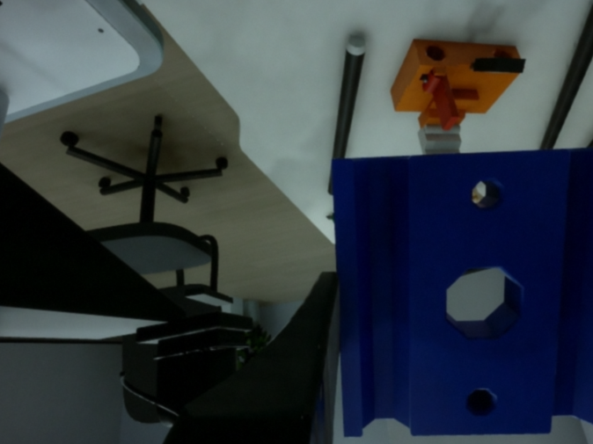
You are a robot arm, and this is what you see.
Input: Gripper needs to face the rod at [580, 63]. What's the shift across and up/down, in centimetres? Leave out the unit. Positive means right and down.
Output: (+16.2, -6.7)
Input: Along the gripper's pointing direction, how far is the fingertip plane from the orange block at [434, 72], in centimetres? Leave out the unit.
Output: 19.4
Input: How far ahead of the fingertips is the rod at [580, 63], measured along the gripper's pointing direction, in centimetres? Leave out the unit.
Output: 23.9
